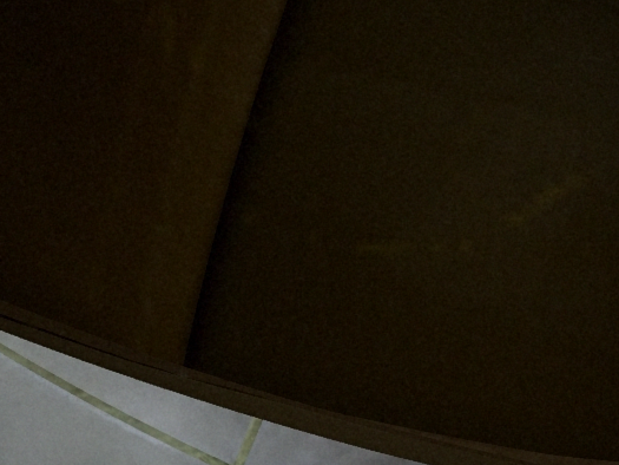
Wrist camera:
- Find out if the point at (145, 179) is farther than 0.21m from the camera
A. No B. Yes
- A. No
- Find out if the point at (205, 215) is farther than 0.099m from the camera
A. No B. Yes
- B. Yes
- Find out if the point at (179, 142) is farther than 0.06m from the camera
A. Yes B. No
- A. Yes
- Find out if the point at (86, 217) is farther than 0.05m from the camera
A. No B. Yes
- B. Yes
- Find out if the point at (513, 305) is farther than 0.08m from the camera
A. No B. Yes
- B. Yes
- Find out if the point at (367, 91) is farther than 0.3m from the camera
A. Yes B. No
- B. No
